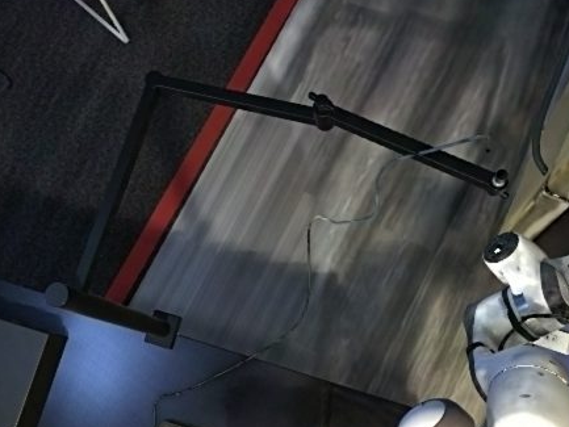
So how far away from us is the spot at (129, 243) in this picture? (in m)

2.23

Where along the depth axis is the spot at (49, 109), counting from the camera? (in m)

2.40

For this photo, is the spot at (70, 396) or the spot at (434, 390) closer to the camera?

spot at (70, 396)

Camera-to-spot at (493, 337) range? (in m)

1.10

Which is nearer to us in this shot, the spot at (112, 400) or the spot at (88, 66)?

spot at (112, 400)

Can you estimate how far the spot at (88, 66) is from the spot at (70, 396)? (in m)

1.44

